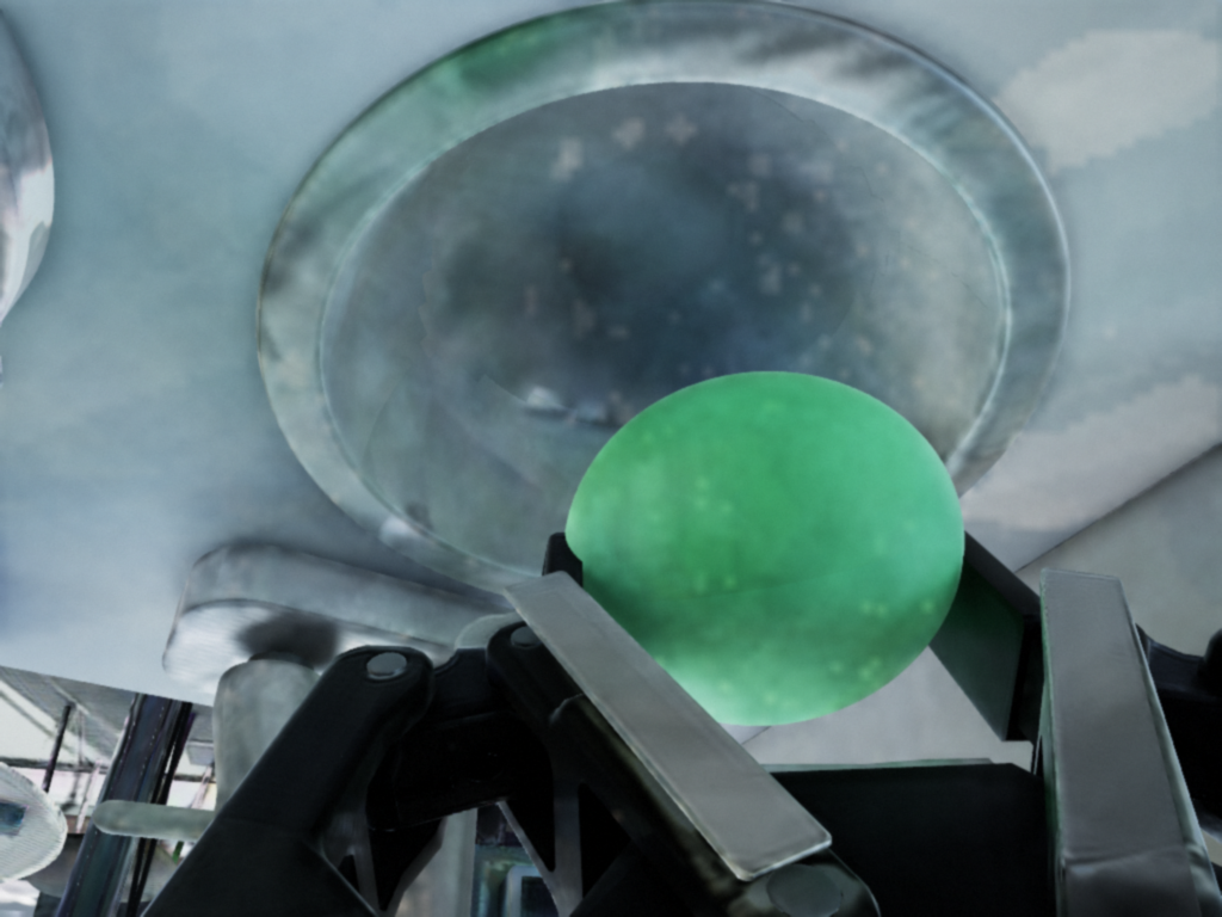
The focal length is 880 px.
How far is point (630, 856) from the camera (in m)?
0.09
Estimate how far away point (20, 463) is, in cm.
19.9
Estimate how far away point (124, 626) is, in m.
0.25
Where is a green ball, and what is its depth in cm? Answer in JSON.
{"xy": [849, 573], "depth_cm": 13.0}
